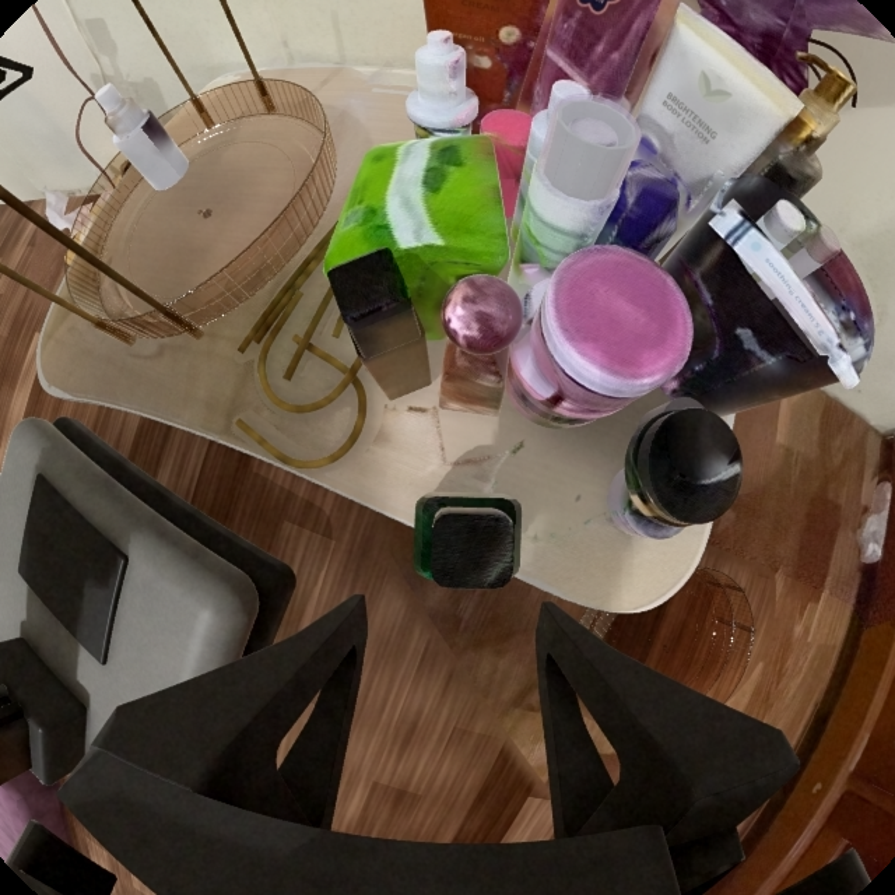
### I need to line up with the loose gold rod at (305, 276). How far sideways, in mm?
Just about 106 millimeters to the left.

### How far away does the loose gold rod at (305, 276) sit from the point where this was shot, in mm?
Somewhere near 263 millimeters.

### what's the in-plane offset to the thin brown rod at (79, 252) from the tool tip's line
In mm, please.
174 millimeters to the left and 125 millimeters up, roughly.

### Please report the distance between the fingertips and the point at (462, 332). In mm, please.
103 millimeters, roughly.

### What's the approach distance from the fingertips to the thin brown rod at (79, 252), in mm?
The thin brown rod at (79, 252): 54 millimeters.

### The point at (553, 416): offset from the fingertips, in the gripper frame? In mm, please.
In the end effector's own frame, reaching the point at (553, 416) takes a move of 52 millimeters to the right, 25 millimeters up and 127 millimeters forward.

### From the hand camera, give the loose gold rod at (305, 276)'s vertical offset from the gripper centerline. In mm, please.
Estimate: 108 millimeters up.

